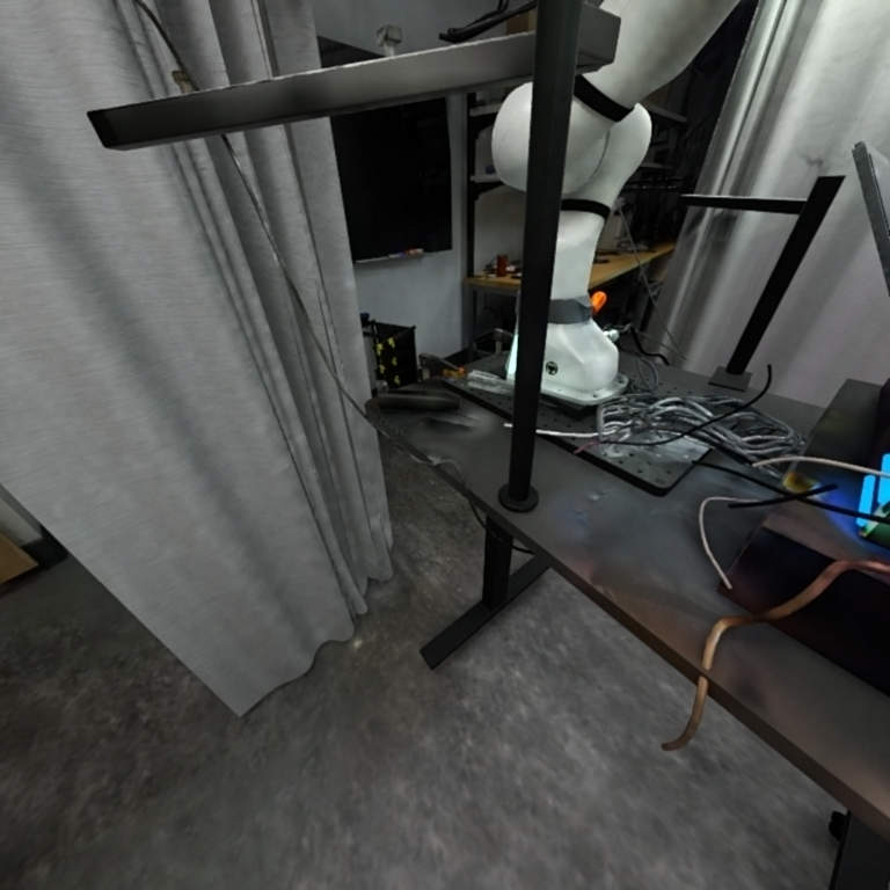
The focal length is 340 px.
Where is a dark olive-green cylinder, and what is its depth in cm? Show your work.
Pixel: (388, 402)
Edges: (376, 394), (461, 400)
Span in pixels = sqrt((461 - 376)**2 + (400 - 394)**2) = 85 px
Physical span ~ 15.2 cm
Distance from the camera = focal length * physical span / span in pixels = 340 * 15.2 / 85 = 60.8 cm
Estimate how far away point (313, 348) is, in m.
0.823
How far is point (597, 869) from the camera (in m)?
0.799
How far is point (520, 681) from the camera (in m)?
1.112
